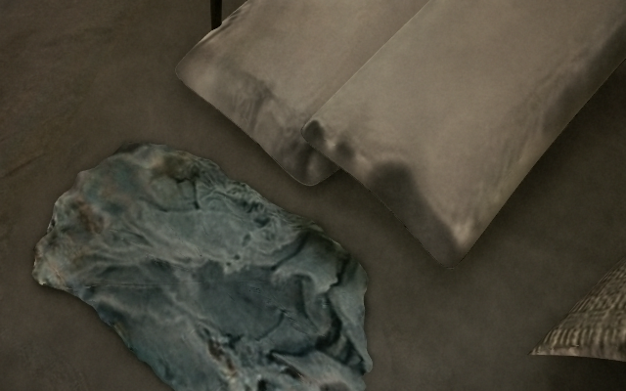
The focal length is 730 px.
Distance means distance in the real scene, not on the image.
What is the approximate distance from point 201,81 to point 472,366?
28.86 inches

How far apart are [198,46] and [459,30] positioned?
20.25 inches

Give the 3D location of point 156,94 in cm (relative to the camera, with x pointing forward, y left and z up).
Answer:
(152.1, 32.5, 21.1)

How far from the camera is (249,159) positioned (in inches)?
57.56

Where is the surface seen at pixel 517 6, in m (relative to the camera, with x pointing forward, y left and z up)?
(1.258, -0.353, 0.326)

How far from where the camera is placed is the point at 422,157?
1.228 meters

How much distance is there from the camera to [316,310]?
4.339 feet

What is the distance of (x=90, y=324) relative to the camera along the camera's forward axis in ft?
4.463

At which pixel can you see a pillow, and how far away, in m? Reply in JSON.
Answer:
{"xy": [459, 147], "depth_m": 1.219}

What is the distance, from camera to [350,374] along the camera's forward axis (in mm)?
1285

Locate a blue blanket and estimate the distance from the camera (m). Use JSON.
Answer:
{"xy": [287, 302], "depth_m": 1.335}

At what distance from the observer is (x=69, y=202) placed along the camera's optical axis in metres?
1.406

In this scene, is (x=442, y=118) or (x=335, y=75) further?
(x=335, y=75)

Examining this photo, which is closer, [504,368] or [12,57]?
[504,368]

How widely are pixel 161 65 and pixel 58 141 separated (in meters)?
0.266

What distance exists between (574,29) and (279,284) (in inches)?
26.87

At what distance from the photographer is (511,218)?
1.368 meters

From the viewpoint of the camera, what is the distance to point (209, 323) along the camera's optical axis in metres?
1.312
